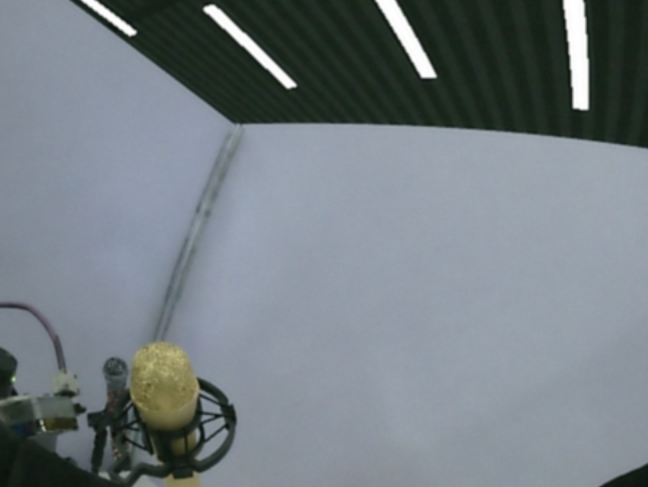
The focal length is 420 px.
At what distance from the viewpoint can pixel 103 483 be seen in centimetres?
5.8

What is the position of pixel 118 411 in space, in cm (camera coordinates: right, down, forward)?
(-15.9, 12.8, 27.9)

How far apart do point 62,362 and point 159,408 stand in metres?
0.104

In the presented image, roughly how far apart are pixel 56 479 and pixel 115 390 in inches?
29.98

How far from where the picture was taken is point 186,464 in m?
0.252

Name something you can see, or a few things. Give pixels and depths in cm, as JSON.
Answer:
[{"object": "black tripod microphone stand", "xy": [182, 470], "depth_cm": 24.7}, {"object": "gold microphone", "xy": [156, 396], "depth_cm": 24.5}]

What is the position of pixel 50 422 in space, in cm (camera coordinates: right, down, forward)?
(-18.0, 11.6, 21.8)

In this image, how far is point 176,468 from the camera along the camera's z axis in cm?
24.8

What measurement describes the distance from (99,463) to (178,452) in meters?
0.566

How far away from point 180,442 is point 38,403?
0.108 metres

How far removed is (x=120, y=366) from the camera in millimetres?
683

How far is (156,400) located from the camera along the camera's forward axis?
0.807 feet

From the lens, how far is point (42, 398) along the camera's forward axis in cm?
22.2

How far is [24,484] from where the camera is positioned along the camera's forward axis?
4.0 cm

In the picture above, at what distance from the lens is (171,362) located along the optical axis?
0.837 ft
